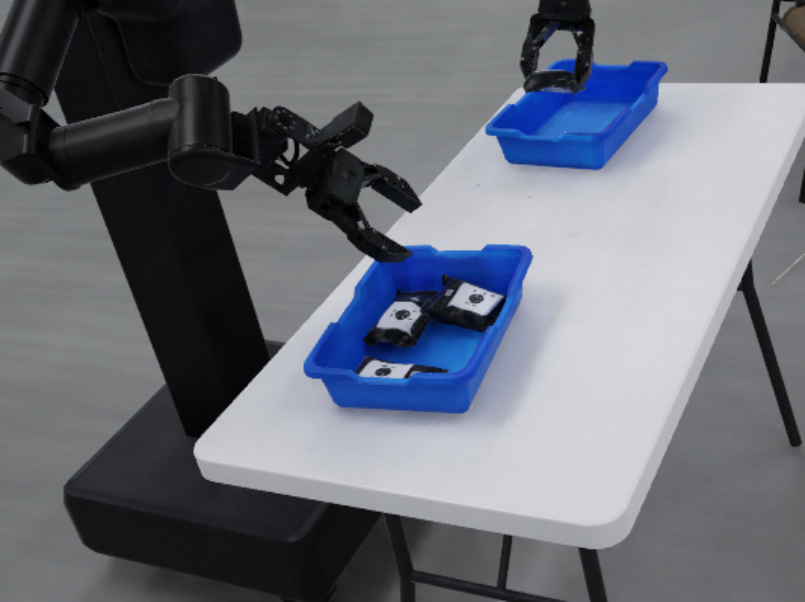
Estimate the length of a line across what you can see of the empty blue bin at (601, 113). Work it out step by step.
Real size ≈ 31.8 cm
Opposite edges: (504, 157), (658, 88)
Apparent size = sqrt((658 - 504)^2 + (157 - 88)^2) = 169 px
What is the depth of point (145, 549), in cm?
231.7
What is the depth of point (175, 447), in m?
2.399
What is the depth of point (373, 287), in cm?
170.8
